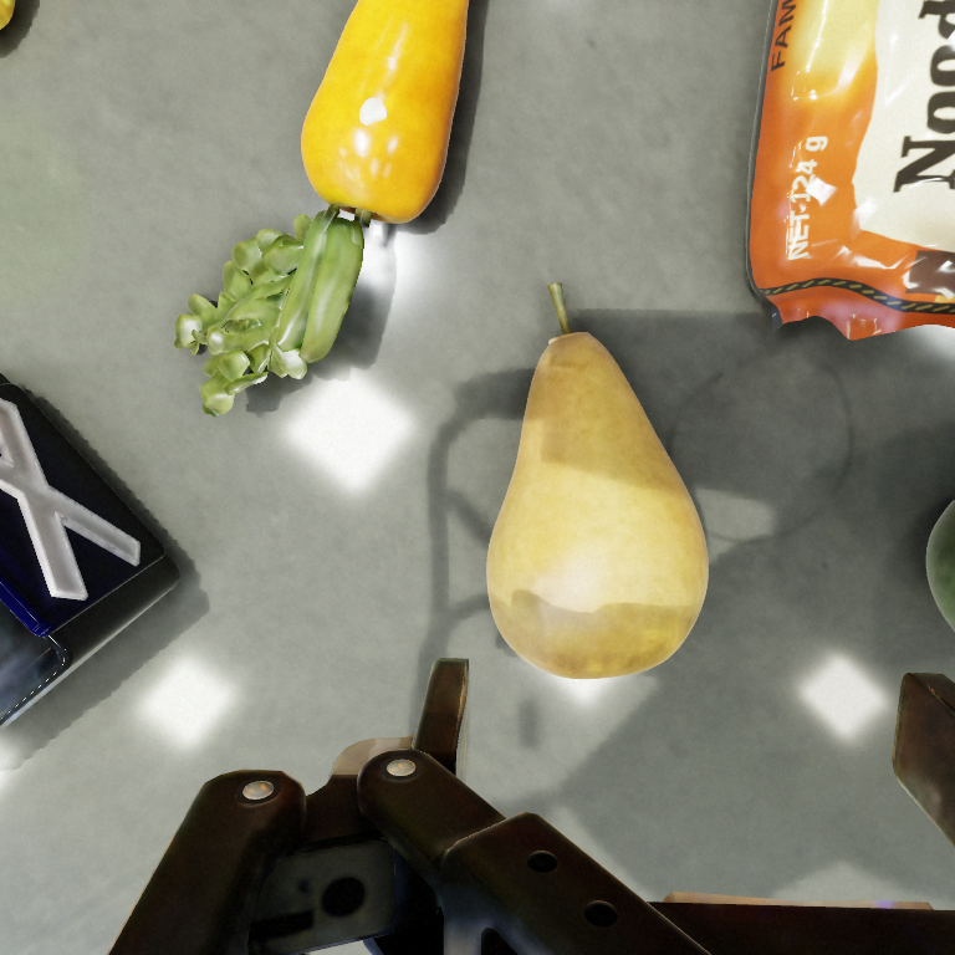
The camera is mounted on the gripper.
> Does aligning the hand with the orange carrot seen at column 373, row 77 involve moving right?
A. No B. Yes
A.
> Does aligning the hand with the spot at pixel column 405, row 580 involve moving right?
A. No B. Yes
A.
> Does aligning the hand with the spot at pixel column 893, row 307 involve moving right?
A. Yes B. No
A.
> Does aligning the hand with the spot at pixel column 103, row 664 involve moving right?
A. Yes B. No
B.
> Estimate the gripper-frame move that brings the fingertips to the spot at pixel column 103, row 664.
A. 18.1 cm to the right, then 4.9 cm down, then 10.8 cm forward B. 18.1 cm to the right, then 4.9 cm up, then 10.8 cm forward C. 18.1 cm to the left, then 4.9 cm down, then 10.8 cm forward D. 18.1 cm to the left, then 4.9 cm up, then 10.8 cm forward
C.
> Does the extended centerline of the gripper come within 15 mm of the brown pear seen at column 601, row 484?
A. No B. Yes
A.
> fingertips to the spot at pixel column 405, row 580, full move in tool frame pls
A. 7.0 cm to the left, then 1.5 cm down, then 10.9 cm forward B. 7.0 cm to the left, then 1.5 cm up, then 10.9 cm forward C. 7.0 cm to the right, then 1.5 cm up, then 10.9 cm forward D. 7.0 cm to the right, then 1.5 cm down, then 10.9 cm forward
A.
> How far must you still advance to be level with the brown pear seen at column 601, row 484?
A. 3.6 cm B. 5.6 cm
B.
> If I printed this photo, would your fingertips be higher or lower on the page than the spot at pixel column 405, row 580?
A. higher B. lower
B.
